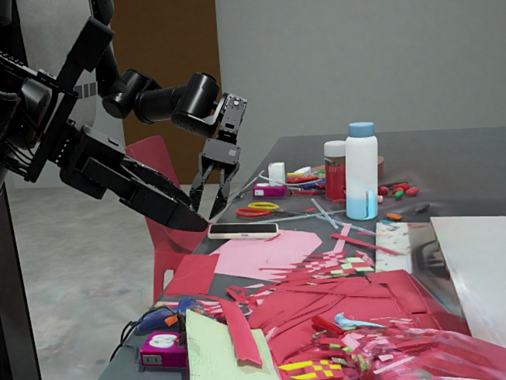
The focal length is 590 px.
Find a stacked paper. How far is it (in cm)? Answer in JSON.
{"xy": [359, 289], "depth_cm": 104.3}
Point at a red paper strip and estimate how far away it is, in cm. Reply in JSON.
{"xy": [241, 329], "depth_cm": 91.7}
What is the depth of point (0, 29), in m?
0.94
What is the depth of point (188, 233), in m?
2.36
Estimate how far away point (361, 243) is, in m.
1.29
